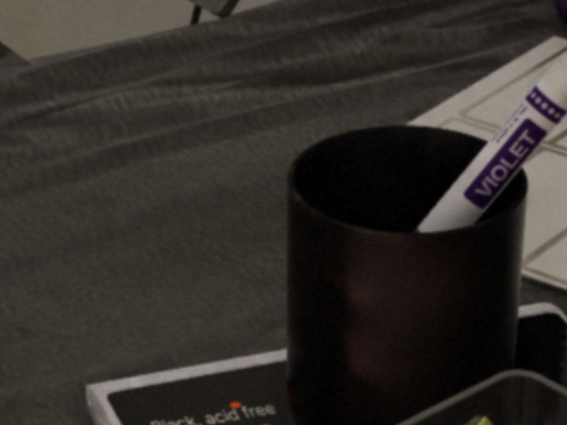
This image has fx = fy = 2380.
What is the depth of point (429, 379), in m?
0.805
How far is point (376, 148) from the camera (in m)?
0.855
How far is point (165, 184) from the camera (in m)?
1.080
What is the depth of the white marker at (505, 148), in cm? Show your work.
Physical span ≈ 1.4 cm
Edges: (492, 137), (523, 164)
Span in the image = √((523 - 492)² + (164 - 137)²) = 41 px
Distance from the camera = focal length · physical span / span in the image = 2380 · 1.4 / 41 = 81.3 cm
